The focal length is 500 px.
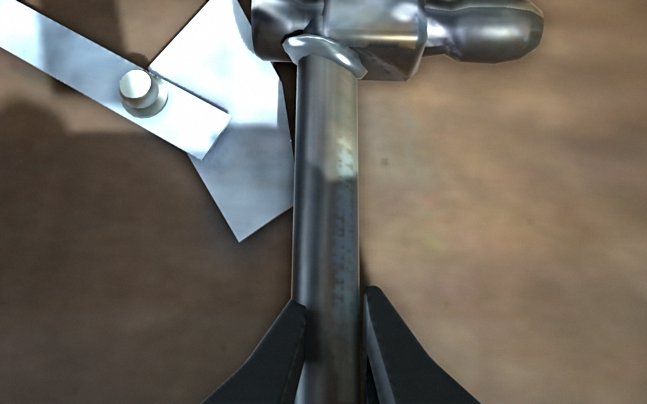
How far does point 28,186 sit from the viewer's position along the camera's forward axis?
0.132 meters

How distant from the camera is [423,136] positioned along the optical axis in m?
0.134

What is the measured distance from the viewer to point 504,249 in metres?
0.125

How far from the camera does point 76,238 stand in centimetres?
12.8

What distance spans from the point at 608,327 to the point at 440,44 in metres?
0.080

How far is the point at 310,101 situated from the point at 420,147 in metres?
0.035

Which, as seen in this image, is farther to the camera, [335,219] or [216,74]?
[216,74]

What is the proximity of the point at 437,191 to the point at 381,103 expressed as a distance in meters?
0.029

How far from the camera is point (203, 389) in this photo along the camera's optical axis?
0.118m

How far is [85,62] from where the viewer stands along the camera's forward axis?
13.4cm

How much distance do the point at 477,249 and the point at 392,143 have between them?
0.035 metres

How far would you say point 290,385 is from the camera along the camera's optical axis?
79 millimetres

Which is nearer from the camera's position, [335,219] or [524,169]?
[335,219]

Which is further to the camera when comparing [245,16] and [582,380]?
[245,16]

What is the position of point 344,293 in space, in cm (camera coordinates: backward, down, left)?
(-10.4, 1.9, -0.4)

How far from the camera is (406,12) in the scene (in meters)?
0.118

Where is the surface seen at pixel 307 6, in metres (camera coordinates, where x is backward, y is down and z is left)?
(-0.122, -0.048, 0.004)
